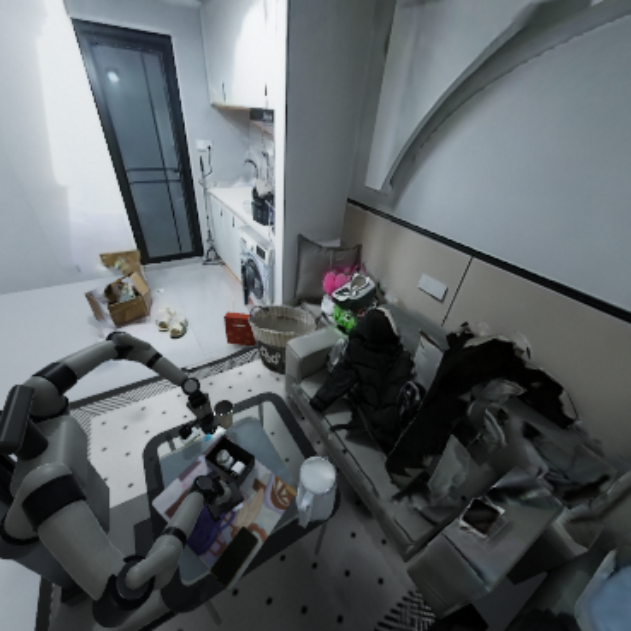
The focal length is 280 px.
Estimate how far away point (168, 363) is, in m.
1.04
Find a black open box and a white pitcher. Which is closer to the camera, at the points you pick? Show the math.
Black open box: pixel (241, 455), depth ~ 126.0 cm
White pitcher: pixel (310, 493), depth ~ 96.3 cm
Compare the depths: 96.3 < 126.0
Closer to the camera: white pitcher
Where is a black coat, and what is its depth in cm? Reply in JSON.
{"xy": [454, 390], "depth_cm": 122.5}
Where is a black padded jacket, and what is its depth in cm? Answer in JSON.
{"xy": [373, 395], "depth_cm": 149.8}
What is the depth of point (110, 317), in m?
2.46
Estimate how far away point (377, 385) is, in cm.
152.8
